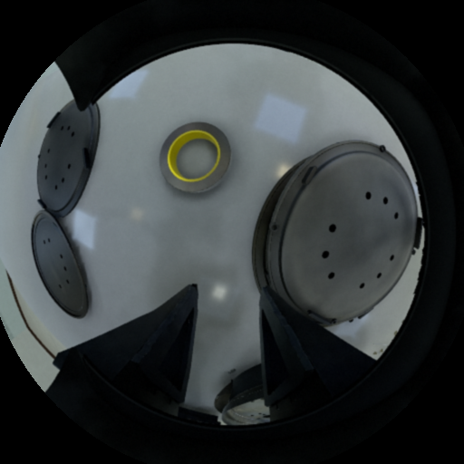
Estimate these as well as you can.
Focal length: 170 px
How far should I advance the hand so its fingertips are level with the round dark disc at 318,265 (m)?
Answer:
0.048 m
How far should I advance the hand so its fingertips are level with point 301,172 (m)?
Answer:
0.064 m
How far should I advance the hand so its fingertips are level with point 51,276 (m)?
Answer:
0.058 m
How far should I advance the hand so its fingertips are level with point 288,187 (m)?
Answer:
0.061 m
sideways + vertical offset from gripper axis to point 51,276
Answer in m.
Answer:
left by 0.360 m / down by 0.087 m
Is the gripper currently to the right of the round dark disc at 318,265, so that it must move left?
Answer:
no
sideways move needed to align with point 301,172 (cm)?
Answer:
right by 5.7 cm
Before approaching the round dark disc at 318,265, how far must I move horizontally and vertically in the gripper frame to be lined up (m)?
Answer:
right by 0.082 m / down by 0.015 m
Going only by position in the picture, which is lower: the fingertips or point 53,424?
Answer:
point 53,424
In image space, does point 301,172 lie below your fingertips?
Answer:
no
